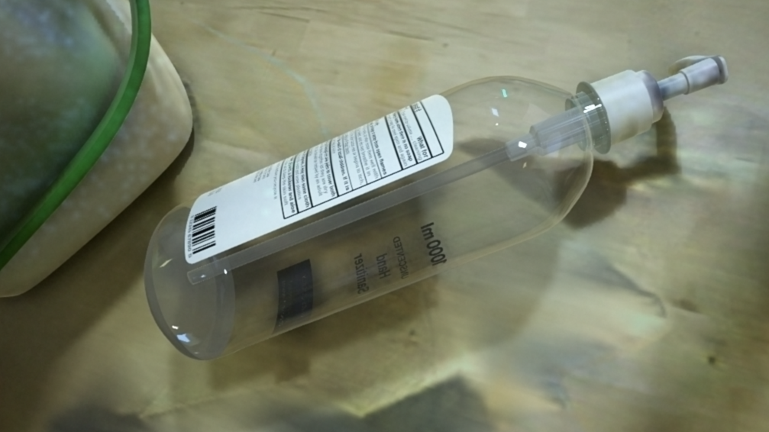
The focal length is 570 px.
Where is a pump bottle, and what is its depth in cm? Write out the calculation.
Pixel: (413, 182)
Opposite edges: (145, 295), (607, 118)
Apparent size = sqrt((607 - 145)^2 + (295 - 118)^2) = 495 px
True size: about 21.2 cm
Distance from the camera = focal length * true size / apparent size = 570 * 21.2 / 495 = 24.4 cm
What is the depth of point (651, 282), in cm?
27.8
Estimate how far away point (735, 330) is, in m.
0.265
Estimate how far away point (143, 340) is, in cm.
32.9
